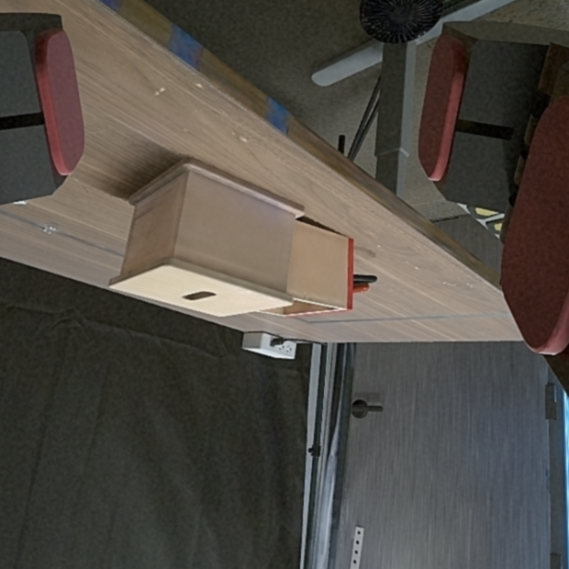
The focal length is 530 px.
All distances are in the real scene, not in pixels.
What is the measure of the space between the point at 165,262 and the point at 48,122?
0.35m

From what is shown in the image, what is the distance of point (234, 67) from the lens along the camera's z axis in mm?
1716

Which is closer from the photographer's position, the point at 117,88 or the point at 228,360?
the point at 117,88

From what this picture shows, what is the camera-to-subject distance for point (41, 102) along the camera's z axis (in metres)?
0.12

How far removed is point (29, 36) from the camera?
4.51 inches

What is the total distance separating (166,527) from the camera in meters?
1.18

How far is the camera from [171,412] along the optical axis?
120.7cm

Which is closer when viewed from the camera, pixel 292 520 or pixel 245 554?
pixel 245 554

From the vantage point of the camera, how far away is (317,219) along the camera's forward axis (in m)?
0.62

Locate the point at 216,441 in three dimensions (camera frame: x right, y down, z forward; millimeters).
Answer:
(-167, 382, 1299)

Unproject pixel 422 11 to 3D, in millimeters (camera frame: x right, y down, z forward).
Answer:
(340, -673, 1306)

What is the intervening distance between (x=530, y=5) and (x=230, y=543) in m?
1.54

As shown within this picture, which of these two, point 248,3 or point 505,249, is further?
point 248,3

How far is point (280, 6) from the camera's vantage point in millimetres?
1445

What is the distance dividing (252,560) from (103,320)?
72.3 cm

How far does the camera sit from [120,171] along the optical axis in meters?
0.55

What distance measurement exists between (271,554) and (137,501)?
44.2cm
